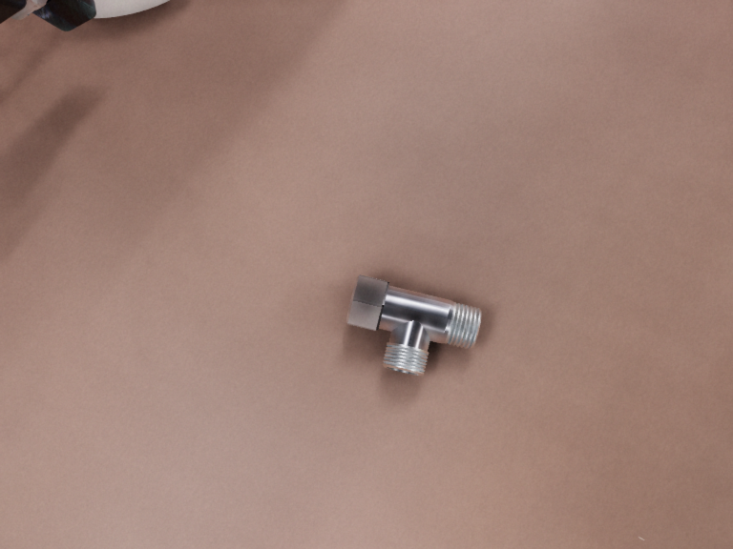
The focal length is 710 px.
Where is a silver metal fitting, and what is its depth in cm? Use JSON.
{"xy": [429, 314], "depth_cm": 31.4}
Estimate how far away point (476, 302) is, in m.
0.34
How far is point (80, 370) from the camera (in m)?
0.34
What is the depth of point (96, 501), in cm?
31.8
